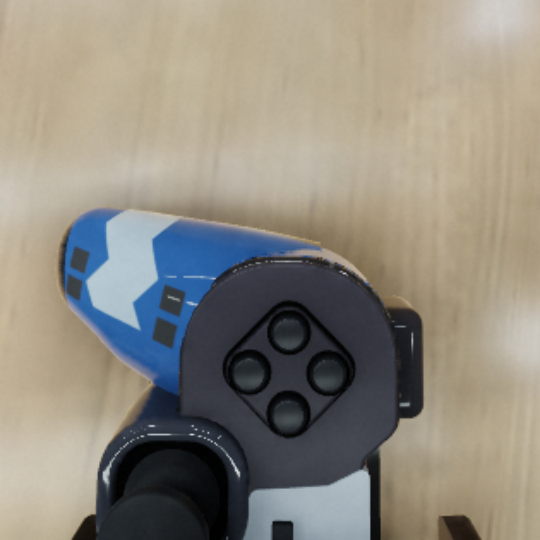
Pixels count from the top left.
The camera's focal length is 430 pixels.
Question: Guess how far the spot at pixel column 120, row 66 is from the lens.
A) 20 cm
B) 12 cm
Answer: B) 12 cm

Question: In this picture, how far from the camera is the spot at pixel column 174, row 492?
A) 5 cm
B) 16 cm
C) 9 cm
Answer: C) 9 cm

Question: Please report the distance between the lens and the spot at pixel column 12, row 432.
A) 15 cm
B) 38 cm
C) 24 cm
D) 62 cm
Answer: A) 15 cm

